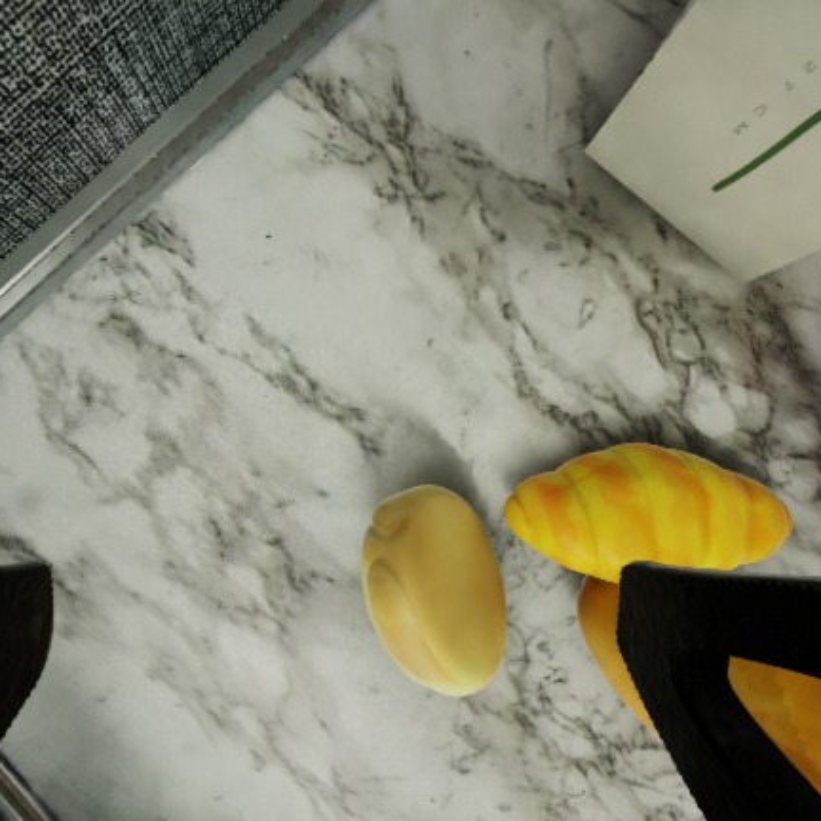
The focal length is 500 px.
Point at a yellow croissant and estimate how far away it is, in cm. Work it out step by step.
Position in the image: (603, 491)
Endpoints: (509, 526), (775, 494)
Size in the image = √((775 − 509)² + (526 − 494)²) = 268 px
Physical size ≈ 12.1 cm
Distance from the camera = focal length × physical size ÷ size in the image = 500 × 12.1 ÷ 268 = 22.6 cm
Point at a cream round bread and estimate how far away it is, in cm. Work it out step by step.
Position in the image: (445, 571)
Endpoints: (401, 492), (469, 695)
Size in the image = √((469 − 401)² + (695 − 492)²) = 214 px
Physical size ≈ 7.9 cm
Distance from the camera = focal length × physical size ÷ size in the image = 500 × 7.9 ÷ 214 = 18.5 cm
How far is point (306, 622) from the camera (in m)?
0.25
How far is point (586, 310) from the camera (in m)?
0.27
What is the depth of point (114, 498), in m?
0.25
